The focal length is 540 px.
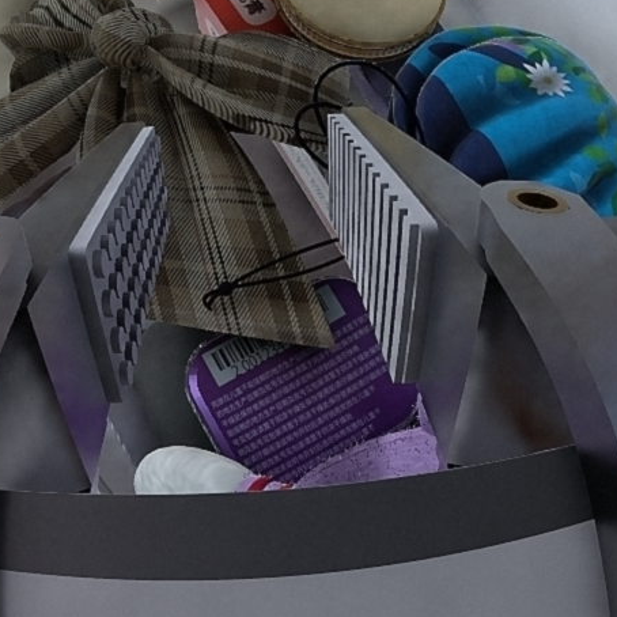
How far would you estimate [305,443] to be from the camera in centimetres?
13.3

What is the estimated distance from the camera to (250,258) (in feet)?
0.422

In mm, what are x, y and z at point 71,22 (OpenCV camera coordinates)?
(-65, -80, 124)

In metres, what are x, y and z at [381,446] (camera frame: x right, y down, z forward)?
(0.015, 0.029, 0.109)

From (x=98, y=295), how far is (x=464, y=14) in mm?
204

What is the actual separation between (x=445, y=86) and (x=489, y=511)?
0.384 ft

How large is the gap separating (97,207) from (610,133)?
0.130 m

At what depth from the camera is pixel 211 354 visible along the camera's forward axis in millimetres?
136

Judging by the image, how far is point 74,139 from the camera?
0.132 metres

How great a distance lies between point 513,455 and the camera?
57 millimetres

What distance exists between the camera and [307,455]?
13.3 cm

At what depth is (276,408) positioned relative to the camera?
0.134 metres

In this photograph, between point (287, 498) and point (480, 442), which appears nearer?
point (287, 498)

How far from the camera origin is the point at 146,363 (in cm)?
15.4

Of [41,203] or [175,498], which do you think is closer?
[175,498]

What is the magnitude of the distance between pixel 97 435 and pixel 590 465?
50mm

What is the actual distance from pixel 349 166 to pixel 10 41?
111 millimetres

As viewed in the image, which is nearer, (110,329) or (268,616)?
(268,616)

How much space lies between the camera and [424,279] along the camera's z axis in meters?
0.058

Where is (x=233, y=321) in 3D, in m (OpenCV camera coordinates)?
(-0.018, 0.003, 0.128)
